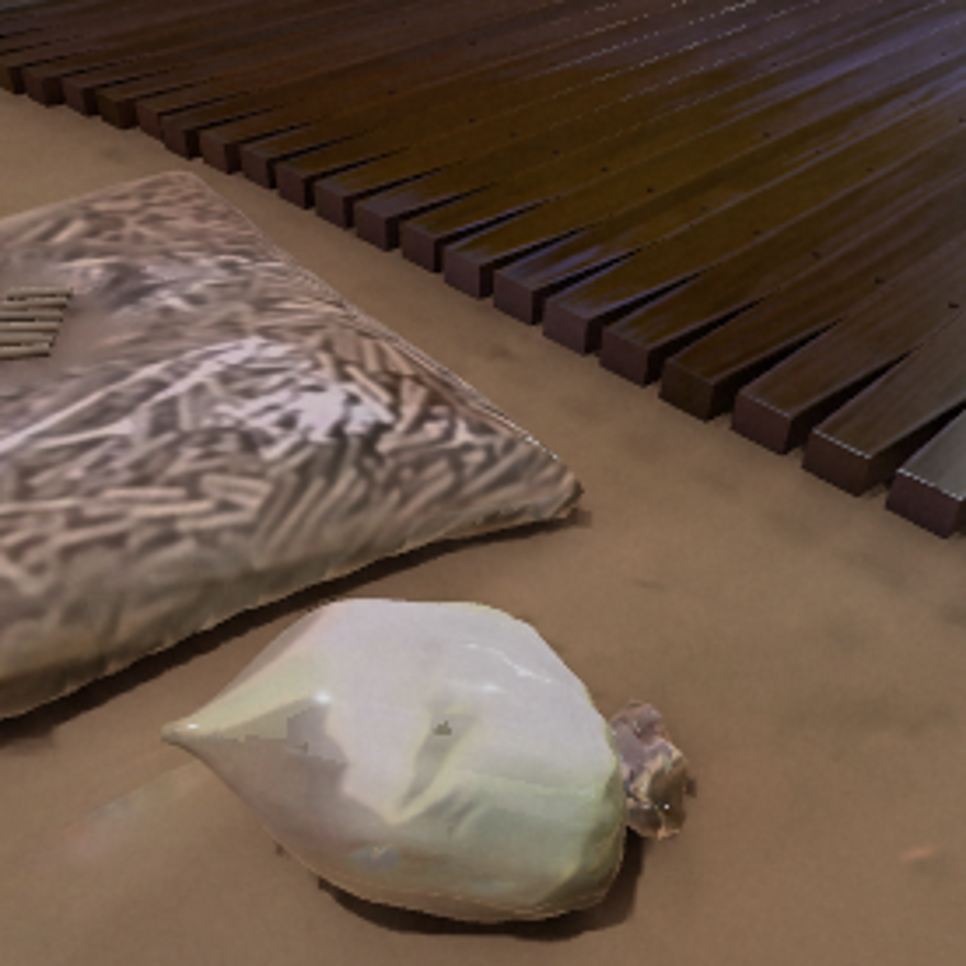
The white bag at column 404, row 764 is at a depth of 10.2 inches.
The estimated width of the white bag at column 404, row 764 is 4.6 inches.
